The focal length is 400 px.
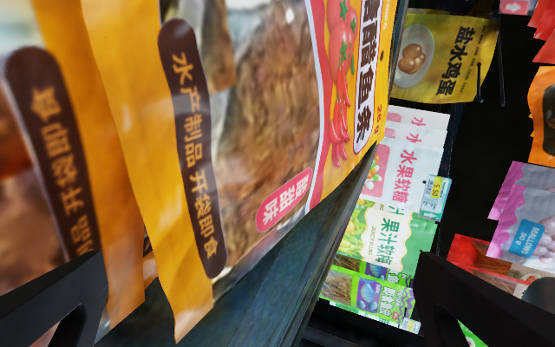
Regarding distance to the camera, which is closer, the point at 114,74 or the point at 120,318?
the point at 114,74

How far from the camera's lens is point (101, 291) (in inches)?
4.40

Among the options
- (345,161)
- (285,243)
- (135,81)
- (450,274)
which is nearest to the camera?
(450,274)

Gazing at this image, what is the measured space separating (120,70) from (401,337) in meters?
0.44

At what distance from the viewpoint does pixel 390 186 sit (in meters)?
0.75

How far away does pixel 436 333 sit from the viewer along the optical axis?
0.340 ft

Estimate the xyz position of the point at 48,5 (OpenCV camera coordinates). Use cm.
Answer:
(-6.2, -4.5, 10.9)

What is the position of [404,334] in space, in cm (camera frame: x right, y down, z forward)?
(14.4, 18.2, 45.6)

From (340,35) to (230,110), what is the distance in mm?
92

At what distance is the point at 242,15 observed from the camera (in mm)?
140

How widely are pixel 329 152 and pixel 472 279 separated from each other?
13.9 cm

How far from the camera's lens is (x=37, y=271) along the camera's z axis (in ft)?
0.39

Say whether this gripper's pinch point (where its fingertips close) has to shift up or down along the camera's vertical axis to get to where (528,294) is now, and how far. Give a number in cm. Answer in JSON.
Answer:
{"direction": "down", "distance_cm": 8.6}

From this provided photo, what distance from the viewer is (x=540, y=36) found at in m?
0.55

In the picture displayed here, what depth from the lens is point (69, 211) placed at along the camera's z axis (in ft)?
0.41

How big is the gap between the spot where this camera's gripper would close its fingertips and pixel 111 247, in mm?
64

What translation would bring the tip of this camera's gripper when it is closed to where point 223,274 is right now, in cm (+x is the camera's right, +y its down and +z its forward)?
(-1.9, 1.7, 6.0)

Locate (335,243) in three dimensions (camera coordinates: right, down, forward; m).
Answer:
(0.036, 0.044, 0.252)

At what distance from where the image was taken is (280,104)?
0.17 m

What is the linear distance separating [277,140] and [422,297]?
89 millimetres

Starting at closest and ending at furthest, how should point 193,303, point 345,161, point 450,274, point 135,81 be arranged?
point 450,274 < point 135,81 < point 193,303 < point 345,161

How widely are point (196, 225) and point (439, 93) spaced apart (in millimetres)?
661

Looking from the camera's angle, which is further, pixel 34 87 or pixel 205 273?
pixel 205 273

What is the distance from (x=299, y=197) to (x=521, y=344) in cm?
14.5

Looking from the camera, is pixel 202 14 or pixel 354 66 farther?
pixel 354 66

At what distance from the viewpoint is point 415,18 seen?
2.128ft

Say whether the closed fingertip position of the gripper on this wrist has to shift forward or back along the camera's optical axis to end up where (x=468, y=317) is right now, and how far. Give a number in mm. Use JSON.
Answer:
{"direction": "back", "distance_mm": 28}
